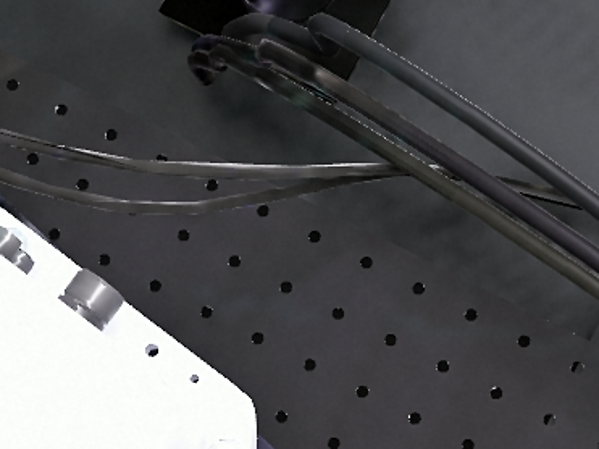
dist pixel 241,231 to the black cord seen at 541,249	0.15 m
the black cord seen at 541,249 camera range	1.52 m
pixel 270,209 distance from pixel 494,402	0.13 m
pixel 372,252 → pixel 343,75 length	0.08 m
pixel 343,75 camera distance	1.62 m
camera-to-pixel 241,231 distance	1.60 m
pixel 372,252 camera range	1.59 m
